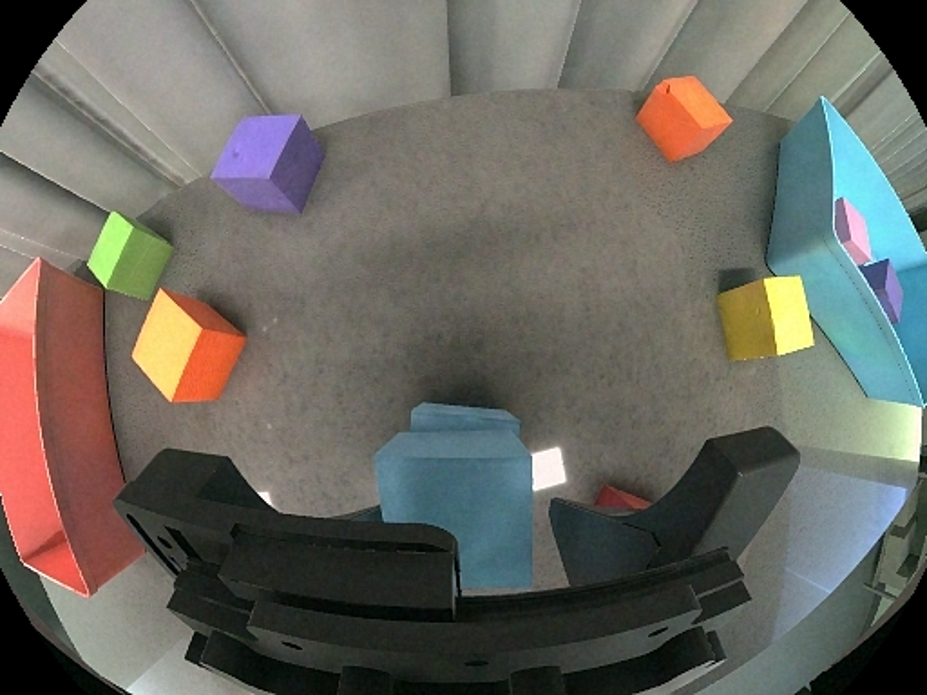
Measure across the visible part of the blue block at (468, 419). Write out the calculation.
True size: about 5.8 cm
Edge pixels: (411, 416), (519, 422)
Apparent size = sqrt((519 - 411)^2 + (422 - 416)^2) = 108 px
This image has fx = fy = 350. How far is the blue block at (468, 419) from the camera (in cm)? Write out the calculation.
Depth = focal length * true size / apparent size = 350 * 5.8 / 108 = 18.8 cm
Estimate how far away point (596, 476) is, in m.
0.24
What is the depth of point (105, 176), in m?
0.18
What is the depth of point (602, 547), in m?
0.09
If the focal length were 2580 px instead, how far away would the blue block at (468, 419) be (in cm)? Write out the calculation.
Depth = focal length * true size / apparent size = 2580 * 5.8 / 108 = 138.6 cm
